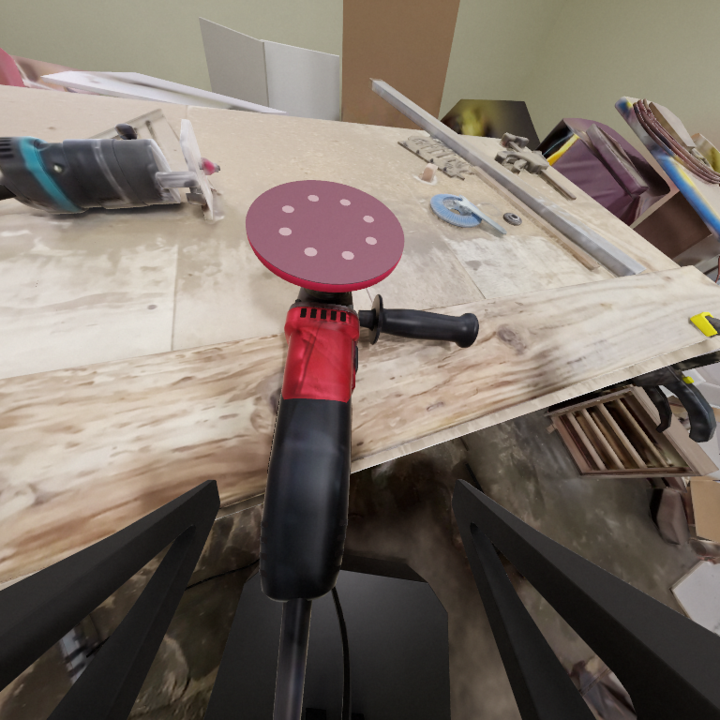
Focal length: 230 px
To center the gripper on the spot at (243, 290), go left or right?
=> Confirmed: left.
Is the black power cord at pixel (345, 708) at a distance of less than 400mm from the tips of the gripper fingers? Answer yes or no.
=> yes
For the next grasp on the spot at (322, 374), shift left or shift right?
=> For the spot at (322, 374), it's left.
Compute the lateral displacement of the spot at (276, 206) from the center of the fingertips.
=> 4.7cm left, approximately.
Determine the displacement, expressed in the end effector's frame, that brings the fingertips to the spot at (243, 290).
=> Shift 12.9cm left, 7.8cm up and 23.1cm forward.
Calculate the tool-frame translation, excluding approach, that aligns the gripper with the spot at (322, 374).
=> Move 1.5cm left and 2.2cm up.
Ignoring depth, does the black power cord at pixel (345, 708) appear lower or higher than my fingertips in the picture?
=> In the picture, the black power cord at pixel (345, 708) appears lower than the fingertips.
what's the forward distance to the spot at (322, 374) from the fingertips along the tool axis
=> 8.1cm in the pointing direction.
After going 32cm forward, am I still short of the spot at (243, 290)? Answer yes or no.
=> no
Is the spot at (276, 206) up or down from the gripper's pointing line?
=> Move up.
